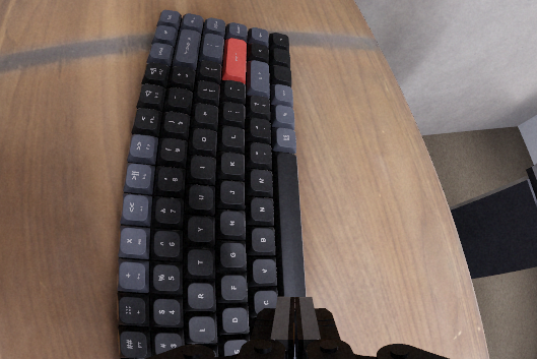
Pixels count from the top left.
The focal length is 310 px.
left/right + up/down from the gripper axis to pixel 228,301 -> left: 3.7 centimeters; down: 1.5 centimeters
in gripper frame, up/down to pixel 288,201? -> up: 4.0 centimeters
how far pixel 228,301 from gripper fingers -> about 6.9 centimeters
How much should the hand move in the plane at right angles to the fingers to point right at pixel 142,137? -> left: 9.2 centimeters; up: 8.0 centimeters
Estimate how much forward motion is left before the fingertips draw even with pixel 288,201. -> about 9.2 centimeters
